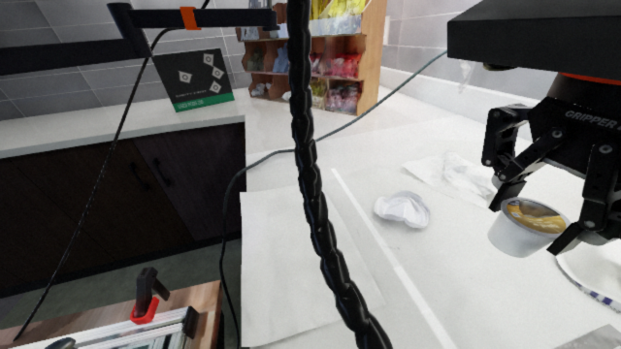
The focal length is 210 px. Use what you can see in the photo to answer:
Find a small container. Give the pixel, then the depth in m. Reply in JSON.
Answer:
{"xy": [506, 234], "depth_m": 0.202}

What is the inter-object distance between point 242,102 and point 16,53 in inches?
34.64

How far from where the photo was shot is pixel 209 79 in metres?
1.053

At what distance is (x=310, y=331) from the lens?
244mm

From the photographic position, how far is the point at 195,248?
1388mm

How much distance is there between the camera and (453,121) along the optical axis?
2.297ft

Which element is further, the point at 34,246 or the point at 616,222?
the point at 34,246

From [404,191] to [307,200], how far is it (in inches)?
13.24

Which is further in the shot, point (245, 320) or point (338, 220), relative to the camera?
point (338, 220)

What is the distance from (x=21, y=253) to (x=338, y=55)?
6.057 ft

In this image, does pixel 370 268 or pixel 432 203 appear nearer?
pixel 370 268

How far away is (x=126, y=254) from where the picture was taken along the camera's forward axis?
1238 millimetres

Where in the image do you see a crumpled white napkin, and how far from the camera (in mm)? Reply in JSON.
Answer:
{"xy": [444, 174], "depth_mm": 434}

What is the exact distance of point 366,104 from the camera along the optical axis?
83.1 centimetres

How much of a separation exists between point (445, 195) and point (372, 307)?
27.8cm

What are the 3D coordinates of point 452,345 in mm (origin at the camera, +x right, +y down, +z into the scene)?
(154, 185, 224)

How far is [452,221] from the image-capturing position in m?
0.359

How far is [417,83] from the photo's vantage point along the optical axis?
2.963ft

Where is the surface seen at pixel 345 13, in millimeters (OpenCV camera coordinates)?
(122, -556, 712)

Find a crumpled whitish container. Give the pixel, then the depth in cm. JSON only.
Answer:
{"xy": [414, 213], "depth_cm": 37.4}
